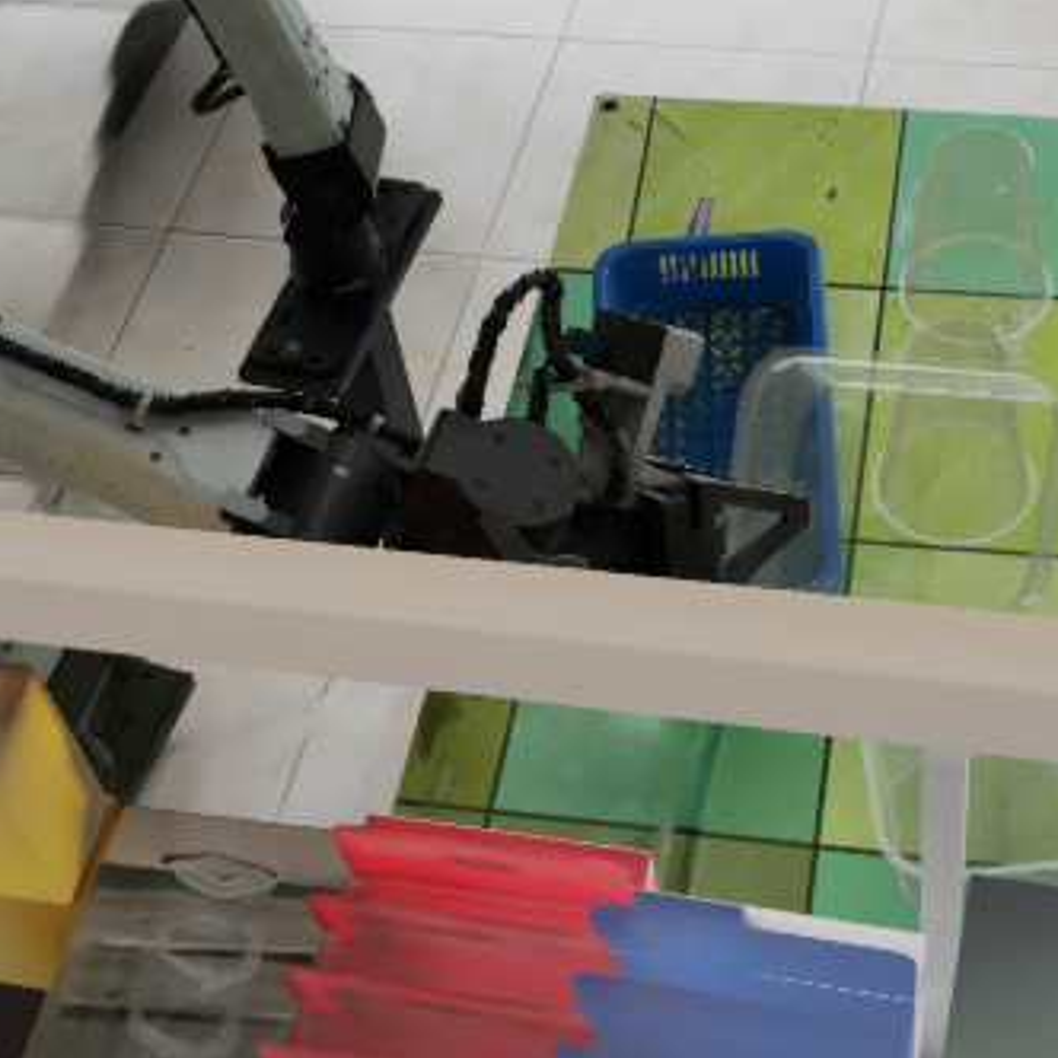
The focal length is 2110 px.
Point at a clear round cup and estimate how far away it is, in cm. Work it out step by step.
Location: (967, 192)
Edge pixels: (915, 220), (1041, 239)
Size in pixels = sqrt((1041 - 915)^2 + (239 - 220)^2) = 127 px
Actual size: about 8.6 cm
Distance from the camera = focal length * actual size / size in pixels = 2110 * 8.6 / 127 = 142.9 cm
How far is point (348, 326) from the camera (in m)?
1.524
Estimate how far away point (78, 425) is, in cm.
94.9
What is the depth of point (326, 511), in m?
0.963
